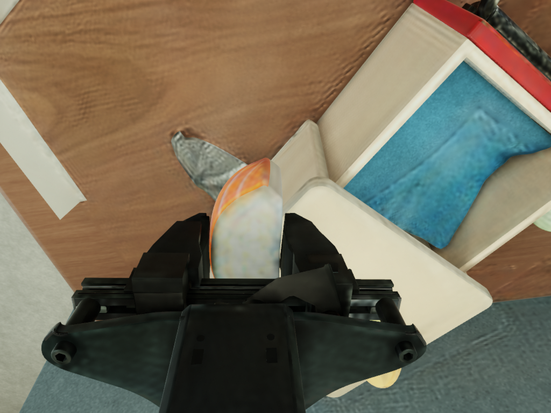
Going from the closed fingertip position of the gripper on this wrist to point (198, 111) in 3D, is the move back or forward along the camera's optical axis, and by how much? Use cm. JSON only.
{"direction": "forward", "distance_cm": 11.3}

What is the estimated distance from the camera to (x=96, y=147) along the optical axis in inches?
11.55

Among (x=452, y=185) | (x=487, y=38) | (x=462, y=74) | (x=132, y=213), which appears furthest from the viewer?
(x=132, y=213)

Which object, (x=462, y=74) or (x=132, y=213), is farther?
(x=132, y=213)

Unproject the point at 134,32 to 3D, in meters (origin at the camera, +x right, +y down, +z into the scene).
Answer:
(-0.088, -0.109, 0.245)

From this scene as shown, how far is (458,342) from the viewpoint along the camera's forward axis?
0.38 meters

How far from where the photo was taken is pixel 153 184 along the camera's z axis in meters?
0.31

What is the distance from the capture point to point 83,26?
0.24 metres

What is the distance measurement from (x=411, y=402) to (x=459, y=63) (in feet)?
0.97

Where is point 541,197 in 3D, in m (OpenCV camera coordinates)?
(0.149, -0.005, 0.221)

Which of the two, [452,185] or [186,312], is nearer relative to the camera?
[186,312]

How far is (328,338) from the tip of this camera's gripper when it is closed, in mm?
69

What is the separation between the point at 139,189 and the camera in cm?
31.6

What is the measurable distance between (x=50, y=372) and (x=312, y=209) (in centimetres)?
41.4

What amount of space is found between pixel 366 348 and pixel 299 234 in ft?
0.16

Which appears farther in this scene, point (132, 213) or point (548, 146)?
point (132, 213)

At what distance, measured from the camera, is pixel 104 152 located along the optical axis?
29.6 centimetres

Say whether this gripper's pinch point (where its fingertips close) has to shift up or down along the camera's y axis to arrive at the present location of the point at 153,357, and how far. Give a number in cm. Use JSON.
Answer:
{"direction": "down", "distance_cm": 3.0}

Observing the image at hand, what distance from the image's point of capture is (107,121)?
0.28m

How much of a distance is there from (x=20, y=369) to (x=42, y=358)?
0.15 metres

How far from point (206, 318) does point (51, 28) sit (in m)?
0.24

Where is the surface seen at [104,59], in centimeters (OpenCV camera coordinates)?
(-11.1, -9.6, 25.5)

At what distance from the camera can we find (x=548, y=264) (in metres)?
0.36

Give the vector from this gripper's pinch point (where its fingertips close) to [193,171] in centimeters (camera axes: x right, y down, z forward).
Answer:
(-5.2, -3.7, 14.2)

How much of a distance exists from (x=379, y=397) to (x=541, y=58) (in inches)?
11.63

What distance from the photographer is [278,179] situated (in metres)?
0.14

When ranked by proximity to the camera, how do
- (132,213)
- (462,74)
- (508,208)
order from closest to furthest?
(462,74) → (508,208) → (132,213)
